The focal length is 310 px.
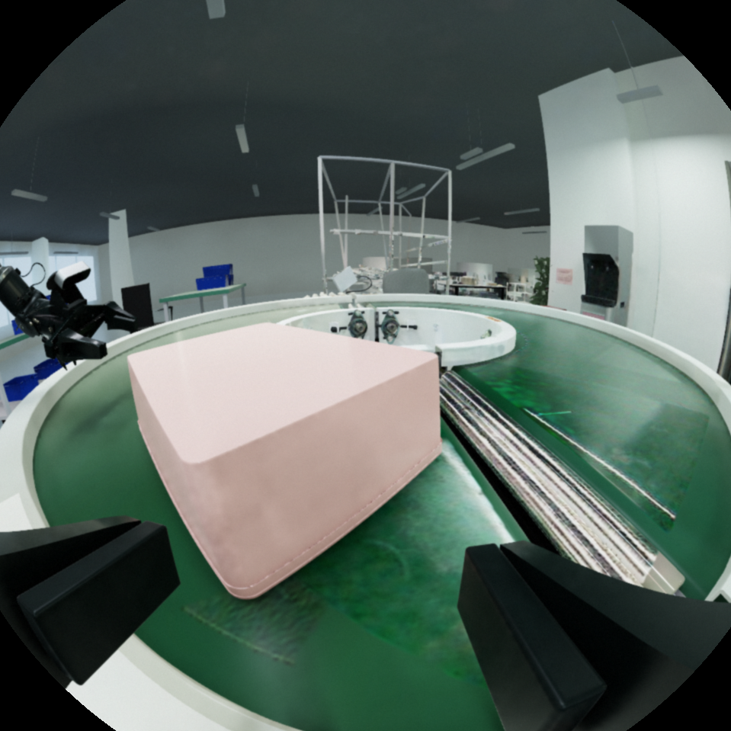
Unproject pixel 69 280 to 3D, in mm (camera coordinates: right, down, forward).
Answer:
(-425, -123, 280)

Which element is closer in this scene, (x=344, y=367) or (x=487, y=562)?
(x=487, y=562)

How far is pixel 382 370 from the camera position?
8.76 inches

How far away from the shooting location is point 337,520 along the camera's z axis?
18.3 centimetres

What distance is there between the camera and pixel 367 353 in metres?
0.27

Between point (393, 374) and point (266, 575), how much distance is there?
157 millimetres

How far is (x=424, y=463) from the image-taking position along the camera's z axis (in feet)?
0.85

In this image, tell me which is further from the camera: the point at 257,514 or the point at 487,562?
the point at 257,514

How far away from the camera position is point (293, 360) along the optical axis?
0.25 metres

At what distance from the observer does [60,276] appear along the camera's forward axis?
0.857ft

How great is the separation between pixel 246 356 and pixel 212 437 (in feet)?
0.48

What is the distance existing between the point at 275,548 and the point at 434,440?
0.560 feet

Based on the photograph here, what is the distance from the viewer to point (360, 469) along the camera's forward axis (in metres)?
0.20

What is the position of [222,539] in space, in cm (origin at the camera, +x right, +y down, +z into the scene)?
(-7.1, 8.6, 12.3)

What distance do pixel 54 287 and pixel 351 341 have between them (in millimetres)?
453

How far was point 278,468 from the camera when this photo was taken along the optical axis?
0.476ft

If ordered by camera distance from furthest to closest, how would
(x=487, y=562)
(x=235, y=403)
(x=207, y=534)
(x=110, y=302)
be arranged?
(x=110, y=302) > (x=235, y=403) > (x=207, y=534) > (x=487, y=562)

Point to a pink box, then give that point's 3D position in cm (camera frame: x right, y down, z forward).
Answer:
(367,414), at (0.1, 3.1, 19.2)
